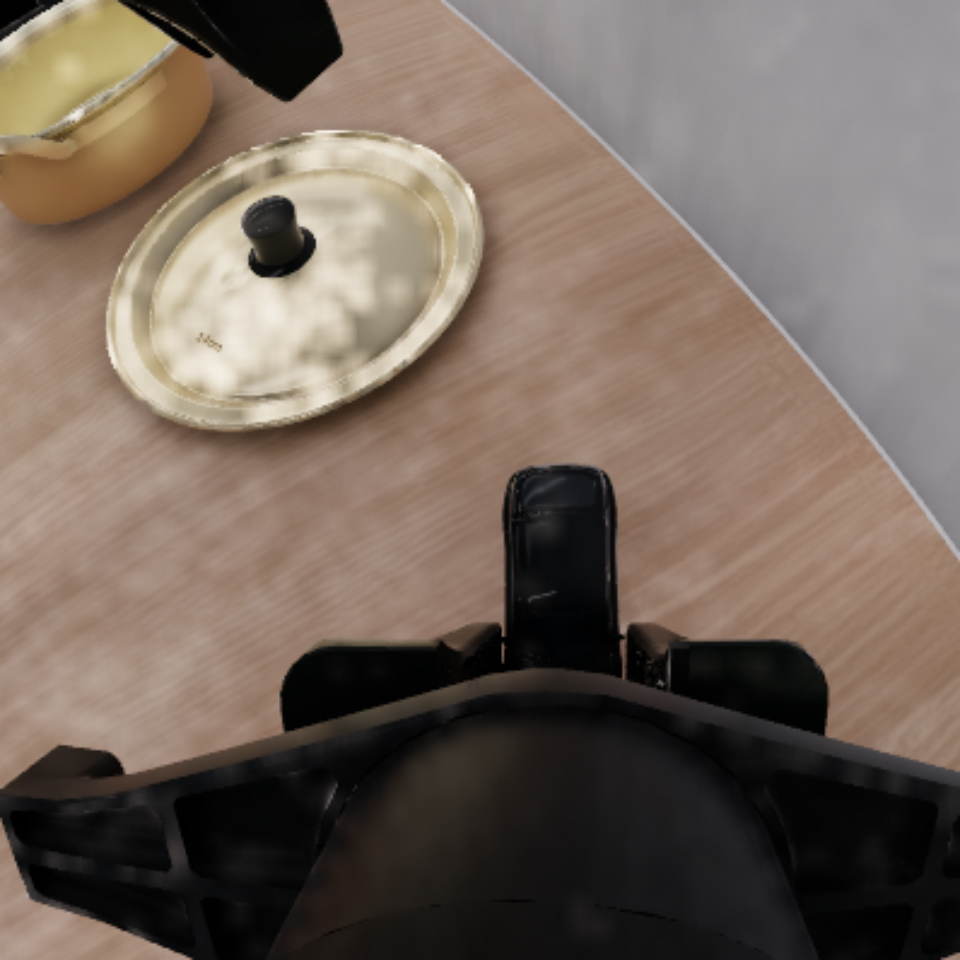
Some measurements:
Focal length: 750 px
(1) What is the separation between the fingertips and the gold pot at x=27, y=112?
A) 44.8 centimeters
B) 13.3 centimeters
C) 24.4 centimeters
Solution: A
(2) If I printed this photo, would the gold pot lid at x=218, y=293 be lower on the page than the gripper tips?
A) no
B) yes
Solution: A
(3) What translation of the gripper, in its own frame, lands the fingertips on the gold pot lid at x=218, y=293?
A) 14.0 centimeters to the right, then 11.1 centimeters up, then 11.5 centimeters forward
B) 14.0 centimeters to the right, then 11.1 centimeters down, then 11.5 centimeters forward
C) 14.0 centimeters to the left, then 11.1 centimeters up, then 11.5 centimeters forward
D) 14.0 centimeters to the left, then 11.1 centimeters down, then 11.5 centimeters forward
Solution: C
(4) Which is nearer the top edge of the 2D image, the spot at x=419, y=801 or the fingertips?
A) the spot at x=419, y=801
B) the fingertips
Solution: B
